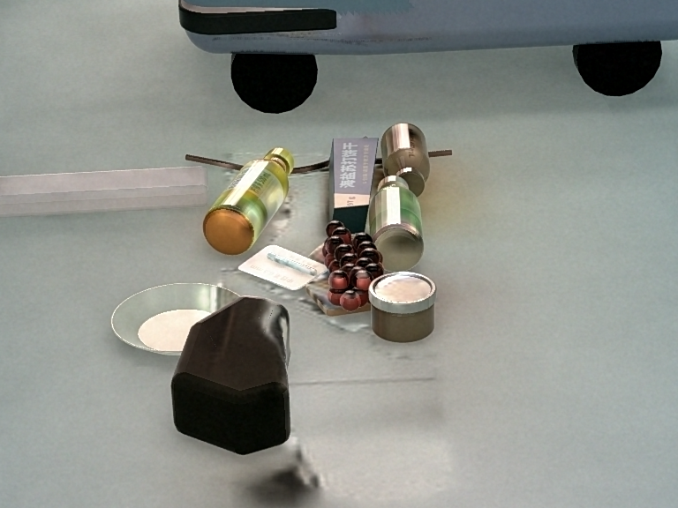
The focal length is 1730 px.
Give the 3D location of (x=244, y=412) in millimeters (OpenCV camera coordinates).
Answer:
(-88, 149, 1624)

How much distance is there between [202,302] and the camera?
75.22 inches

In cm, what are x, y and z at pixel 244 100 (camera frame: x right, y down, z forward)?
(-13.1, -21.1, 238.6)

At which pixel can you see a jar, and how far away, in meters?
(402, 307), 1.814 meters

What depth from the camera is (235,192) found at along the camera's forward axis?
6.650 feet

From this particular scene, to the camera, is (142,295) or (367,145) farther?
(367,145)

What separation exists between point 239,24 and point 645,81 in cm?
58.2

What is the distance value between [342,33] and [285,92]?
14.8 cm

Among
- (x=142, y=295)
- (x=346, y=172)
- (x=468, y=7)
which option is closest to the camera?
(x=142, y=295)

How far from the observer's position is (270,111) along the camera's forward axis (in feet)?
7.858

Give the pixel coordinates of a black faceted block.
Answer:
[239,360]

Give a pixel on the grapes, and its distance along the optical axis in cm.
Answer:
(356, 273), 187.9 cm

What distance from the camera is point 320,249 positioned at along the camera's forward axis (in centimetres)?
201.3

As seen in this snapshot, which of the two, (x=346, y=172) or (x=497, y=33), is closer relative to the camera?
(x=346, y=172)

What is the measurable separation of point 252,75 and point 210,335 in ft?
2.374

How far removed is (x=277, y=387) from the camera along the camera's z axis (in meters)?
1.637

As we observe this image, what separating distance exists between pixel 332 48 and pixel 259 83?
0.435 feet

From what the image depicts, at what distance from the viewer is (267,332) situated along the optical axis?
172.4cm

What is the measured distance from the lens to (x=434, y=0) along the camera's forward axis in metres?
2.260

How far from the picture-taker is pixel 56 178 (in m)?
2.159
